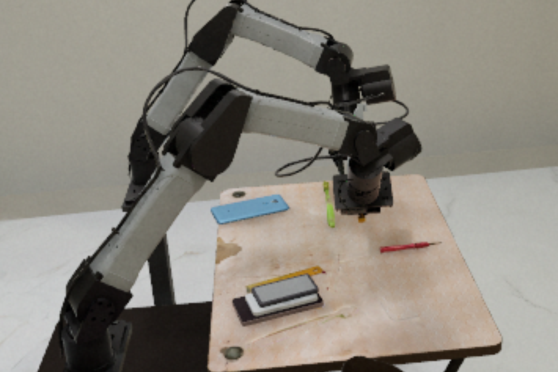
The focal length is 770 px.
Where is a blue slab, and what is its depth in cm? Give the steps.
Pixel: (225, 214)
Edge pixels: (214, 216), (285, 201)
Size in pixels = √((285 − 214)² + (216 − 201)²) = 73 px
Physical size ≈ 15.0 cm
Distance from the camera = focal length × physical size / size in pixels = 770 × 15.0 / 73 = 158.2 cm
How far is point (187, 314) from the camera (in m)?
1.701
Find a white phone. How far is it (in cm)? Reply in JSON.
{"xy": [260, 313], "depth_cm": 124.9}
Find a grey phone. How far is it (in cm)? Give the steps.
Pixel: (271, 295)
Edge pixels: (254, 297), (315, 282)
Size in pixels = √((315 − 254)² + (297 − 282)²) = 63 px
Physical size ≈ 10.6 cm
Distance from the camera = focal length × physical size / size in pixels = 770 × 10.6 / 63 = 129.6 cm
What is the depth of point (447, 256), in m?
1.428
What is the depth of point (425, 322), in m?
1.244
